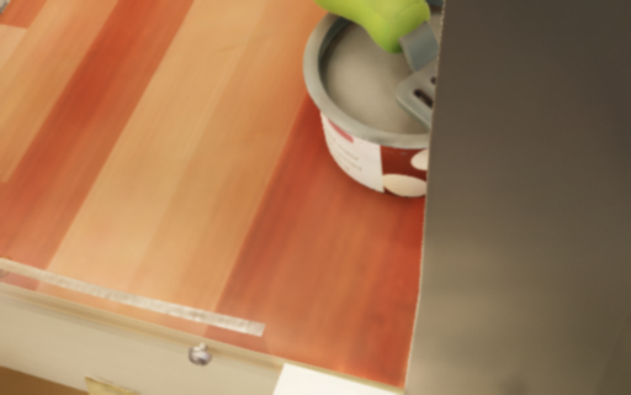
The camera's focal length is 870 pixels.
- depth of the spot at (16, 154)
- approximately 0.308 m
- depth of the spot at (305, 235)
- approximately 0.276 m
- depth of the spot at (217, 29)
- approximately 0.331 m
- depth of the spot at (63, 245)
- approximately 0.284 m
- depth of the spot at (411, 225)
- approximately 0.274 m
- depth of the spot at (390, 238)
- approximately 0.272 m
